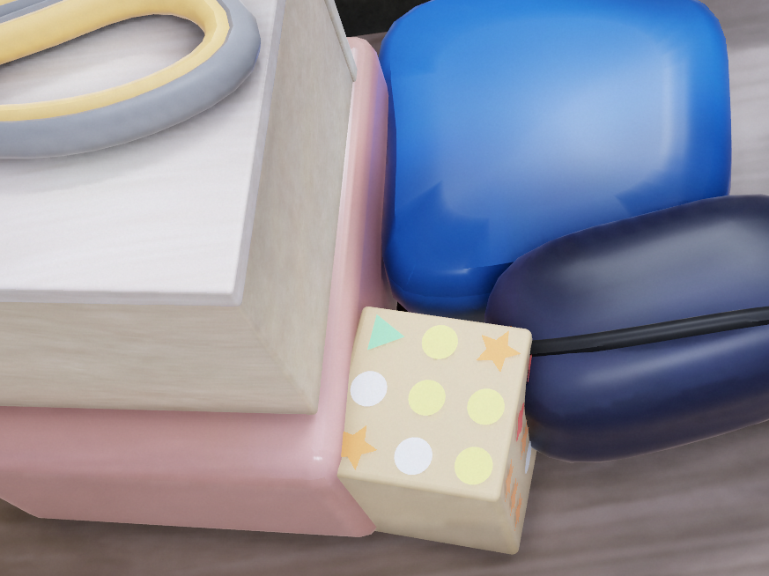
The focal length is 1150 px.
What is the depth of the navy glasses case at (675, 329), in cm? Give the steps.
Physical size ≈ 7.9 cm
Edge pixels: (644, 214), (705, 439)
Size in the image = √((705 − 644)² + (439 − 214)²) = 233 px
Distance from the camera = focal length × physical size / size in the image = 1150 × 7.9 / 233 = 39.0 cm
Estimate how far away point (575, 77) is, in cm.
42.1
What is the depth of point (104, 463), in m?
0.341
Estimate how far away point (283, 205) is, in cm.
30.9
